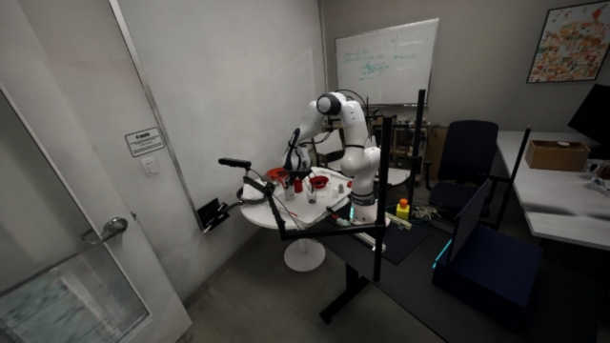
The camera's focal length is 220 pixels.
Comparing the black frying pan located at (234, 204) and the dark navy box located at (481, 256), the smaller distance from the camera belongs to the dark navy box.
The camera's distance to pixel (297, 280) comes out to 1.9 metres.
In this image, pixel (165, 235) is behind pixel (516, 287) by roughly 0.8 metres.
In this image, the depth of pixel (196, 105) is roughly 1.6 metres.
Subtracting the depth of pixel (527, 289) from that of pixel (265, 50) gives 1.4 metres.
The estimated depth of pixel (349, 111) from the camera is 1.0 metres.
